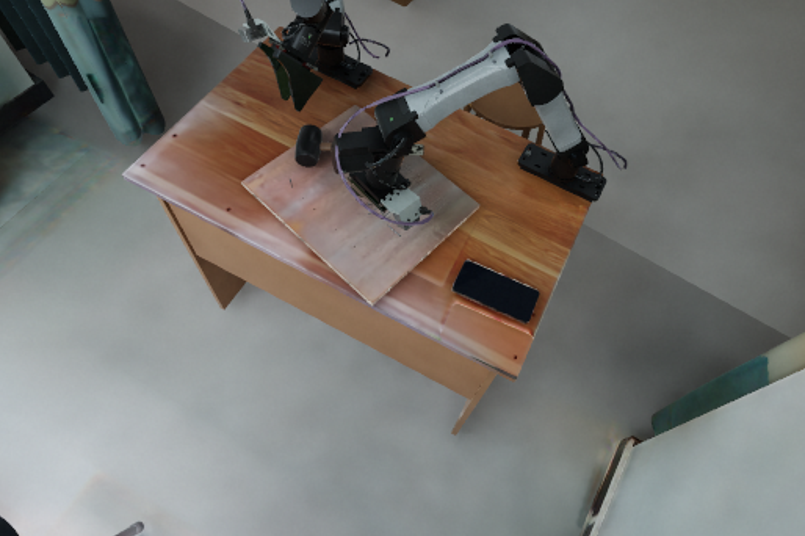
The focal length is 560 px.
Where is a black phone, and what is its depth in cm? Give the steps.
Location: (481, 282)
Opposite edges: (457, 274), (533, 308)
Size in the image = √((533 - 457)² + (308 - 274)²) = 83 px
Real size ≈ 16.4 cm
Distance from the camera = focal length × real size / size in the image = 560 × 16.4 / 83 = 110.7 cm
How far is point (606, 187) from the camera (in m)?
2.213
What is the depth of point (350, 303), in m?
1.234
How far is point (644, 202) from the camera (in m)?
2.196
